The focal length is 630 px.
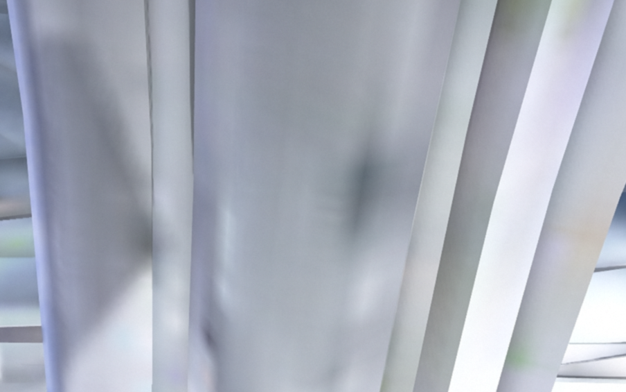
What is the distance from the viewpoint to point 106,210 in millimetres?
53

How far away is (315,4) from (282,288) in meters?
0.021

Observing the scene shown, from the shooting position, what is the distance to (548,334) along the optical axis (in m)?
0.067

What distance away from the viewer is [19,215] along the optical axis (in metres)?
0.146

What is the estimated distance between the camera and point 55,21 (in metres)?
0.047

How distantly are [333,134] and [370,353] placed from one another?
0.021 meters

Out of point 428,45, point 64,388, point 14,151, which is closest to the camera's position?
point 428,45

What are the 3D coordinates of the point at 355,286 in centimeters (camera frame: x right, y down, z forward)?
(0.3, 0.7, 4.8)

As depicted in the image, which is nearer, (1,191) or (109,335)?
(109,335)

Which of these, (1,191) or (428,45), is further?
(1,191)

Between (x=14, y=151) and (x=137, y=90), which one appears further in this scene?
(x=14, y=151)

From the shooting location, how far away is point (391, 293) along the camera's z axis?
0.166ft

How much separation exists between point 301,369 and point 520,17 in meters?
0.031

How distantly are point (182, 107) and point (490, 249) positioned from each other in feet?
0.090

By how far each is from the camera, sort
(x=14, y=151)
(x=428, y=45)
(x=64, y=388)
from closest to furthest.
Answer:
(x=428, y=45) → (x=64, y=388) → (x=14, y=151)

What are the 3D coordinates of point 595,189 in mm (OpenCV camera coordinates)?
(28, -1, 61)

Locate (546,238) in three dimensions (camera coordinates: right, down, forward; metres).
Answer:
(0.024, 0.004, 0.064)

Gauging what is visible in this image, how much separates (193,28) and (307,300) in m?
0.022

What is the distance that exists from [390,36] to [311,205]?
0.041 feet

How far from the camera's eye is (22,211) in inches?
5.72

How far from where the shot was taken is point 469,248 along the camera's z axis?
0.051m

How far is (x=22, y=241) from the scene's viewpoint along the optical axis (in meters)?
0.136

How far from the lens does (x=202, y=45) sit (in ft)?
0.147
